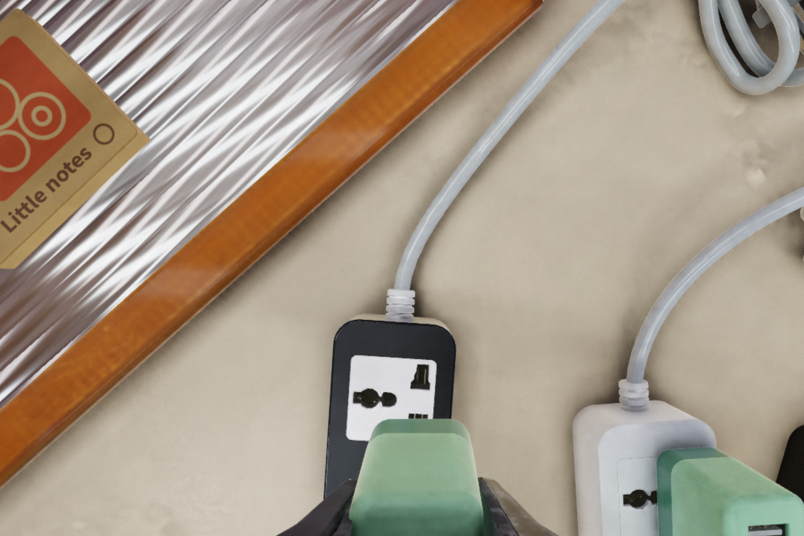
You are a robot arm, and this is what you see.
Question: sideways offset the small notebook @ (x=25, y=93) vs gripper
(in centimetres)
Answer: left 14.8 cm

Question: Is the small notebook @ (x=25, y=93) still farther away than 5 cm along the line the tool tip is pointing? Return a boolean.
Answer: true

